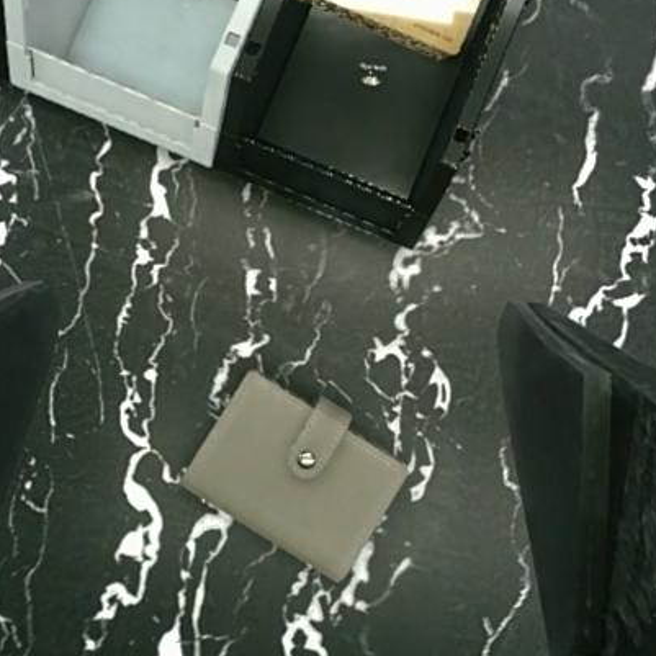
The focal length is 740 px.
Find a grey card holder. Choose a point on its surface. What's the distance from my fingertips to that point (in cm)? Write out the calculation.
Where the fingertips would meet: pixel (290, 280), depth ≈ 14.5 cm
Grey card holder: pixel (270, 429), depth ≈ 40.9 cm
Ahead = object depth - fingertip depth = 40.9 - 14.5 = 26.4 cm
Right of the fingertips ≈ -2.7 cm
Down from the fingertips ≈ 9.3 cm
Distance = sqrt(ahead^2 + right^2 + down^2) = sqrt(26.4^2 + (-2.7)^2 + 9.3^2) = 28.1 cm
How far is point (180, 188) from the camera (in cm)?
43.8
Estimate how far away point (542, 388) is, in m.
0.125
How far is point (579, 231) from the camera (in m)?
0.443
